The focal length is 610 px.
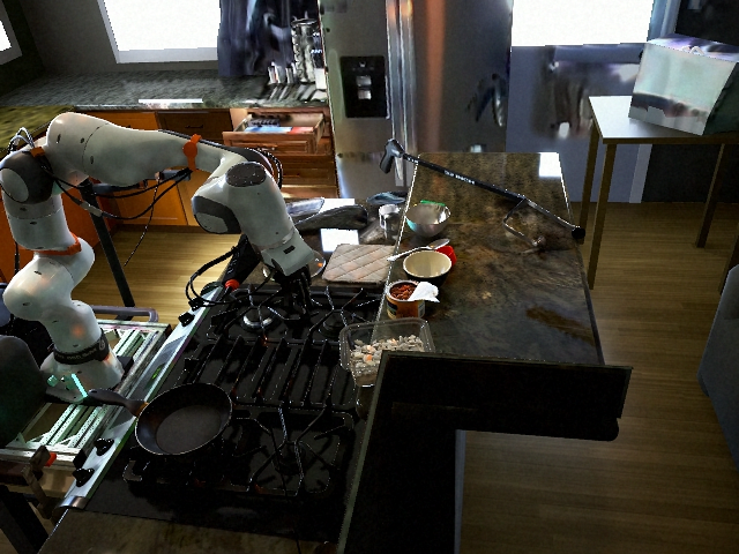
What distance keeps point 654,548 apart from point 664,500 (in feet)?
0.680

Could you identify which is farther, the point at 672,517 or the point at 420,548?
the point at 672,517

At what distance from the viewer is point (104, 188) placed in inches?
68.54

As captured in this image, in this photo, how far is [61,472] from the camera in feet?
4.724

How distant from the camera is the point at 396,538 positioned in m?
1.603

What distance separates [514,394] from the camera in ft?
3.630

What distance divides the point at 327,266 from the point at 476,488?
1044mm

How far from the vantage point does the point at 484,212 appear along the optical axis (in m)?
1.764

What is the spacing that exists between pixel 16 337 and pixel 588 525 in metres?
1.877

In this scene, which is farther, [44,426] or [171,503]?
[44,426]

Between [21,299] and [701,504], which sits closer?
[21,299]

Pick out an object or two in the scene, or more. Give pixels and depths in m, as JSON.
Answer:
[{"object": "bowl", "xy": [439, 268], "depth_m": 1.484}, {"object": "grate", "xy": [204, 345], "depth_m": 1.583}, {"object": "frying pan", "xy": [163, 432], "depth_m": 1.304}]

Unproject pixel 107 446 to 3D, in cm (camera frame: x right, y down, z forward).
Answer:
(-58.8, 38.0, 137.1)

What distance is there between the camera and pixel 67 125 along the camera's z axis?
1.118m

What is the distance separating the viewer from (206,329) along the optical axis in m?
1.684

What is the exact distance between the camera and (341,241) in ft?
6.616

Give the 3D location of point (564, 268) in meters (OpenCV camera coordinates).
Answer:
(0.480, -0.021, 1.505)

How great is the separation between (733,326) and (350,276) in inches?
58.00
